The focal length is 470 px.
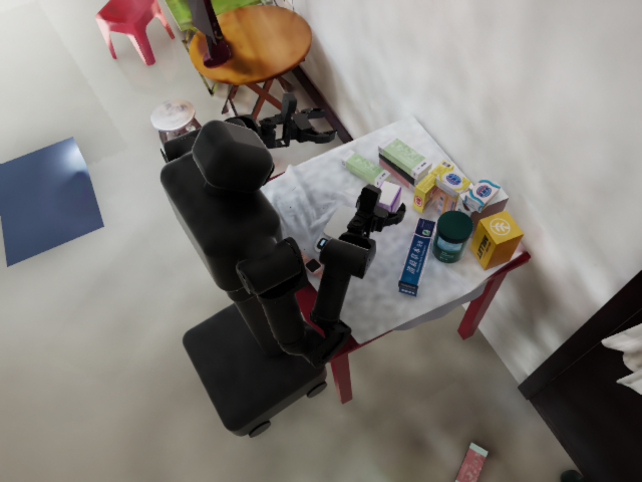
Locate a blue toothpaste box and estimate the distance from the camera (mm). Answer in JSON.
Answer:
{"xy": [422, 234], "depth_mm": 1453}

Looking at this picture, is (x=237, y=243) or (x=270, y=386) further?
(x=270, y=386)

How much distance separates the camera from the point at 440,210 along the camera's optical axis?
156.8cm

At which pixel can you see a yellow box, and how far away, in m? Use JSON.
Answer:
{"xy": [493, 250], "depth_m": 1.359}

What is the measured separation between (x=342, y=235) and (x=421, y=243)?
0.315 metres

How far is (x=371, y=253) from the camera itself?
1.195m

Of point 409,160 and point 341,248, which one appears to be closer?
point 341,248

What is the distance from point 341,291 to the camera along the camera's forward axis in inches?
47.98

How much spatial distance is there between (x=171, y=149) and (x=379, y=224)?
1.986ft

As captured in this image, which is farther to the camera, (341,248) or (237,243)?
(341,248)

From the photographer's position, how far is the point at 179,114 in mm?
2660

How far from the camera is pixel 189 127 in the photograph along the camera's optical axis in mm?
2852

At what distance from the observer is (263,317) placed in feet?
5.117

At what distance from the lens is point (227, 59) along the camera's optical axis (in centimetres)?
237.4

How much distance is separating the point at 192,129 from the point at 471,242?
1.916m

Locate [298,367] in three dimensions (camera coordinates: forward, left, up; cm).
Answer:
(184.6, 8.9, -49.7)

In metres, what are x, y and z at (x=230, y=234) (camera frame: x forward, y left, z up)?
(1.048, 0.204, 0.015)

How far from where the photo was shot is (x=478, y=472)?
1.797 meters

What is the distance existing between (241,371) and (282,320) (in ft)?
2.736
